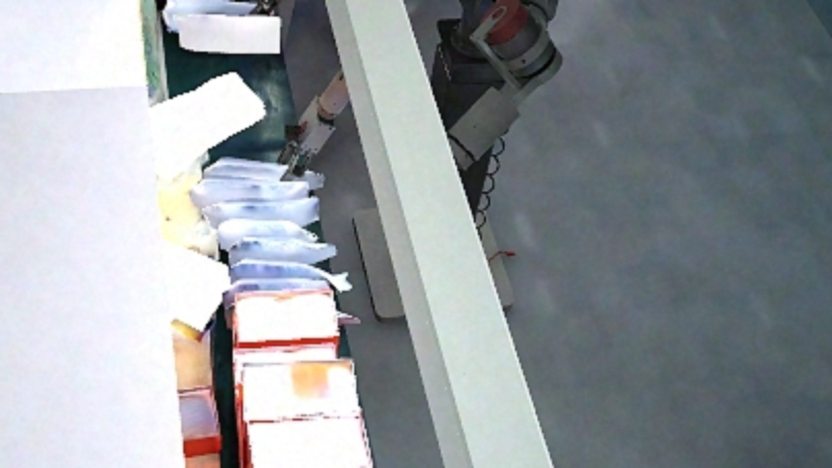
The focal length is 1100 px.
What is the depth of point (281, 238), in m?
2.240
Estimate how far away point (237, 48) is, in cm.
267.3
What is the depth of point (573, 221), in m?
3.524
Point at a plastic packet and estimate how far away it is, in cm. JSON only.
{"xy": [239, 170], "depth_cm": 236.2}
